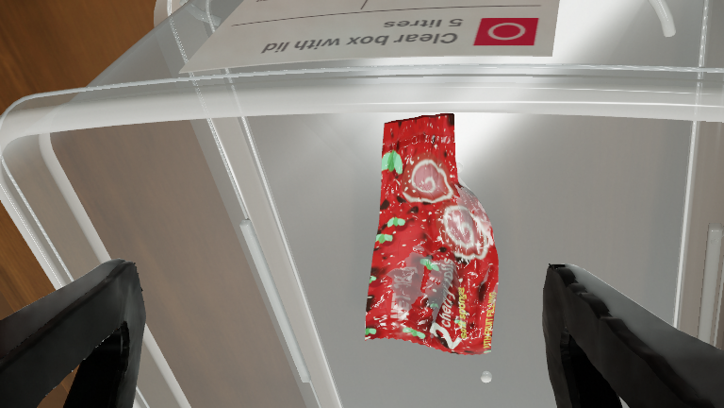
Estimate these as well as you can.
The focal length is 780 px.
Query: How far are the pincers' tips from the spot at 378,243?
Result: About 16.0 cm from the spot at 378,243.
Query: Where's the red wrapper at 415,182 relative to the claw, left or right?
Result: That's right.
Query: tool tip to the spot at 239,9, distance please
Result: Close to 9.3 cm.
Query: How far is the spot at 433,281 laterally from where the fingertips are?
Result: Just about 3.3 cm to the right.
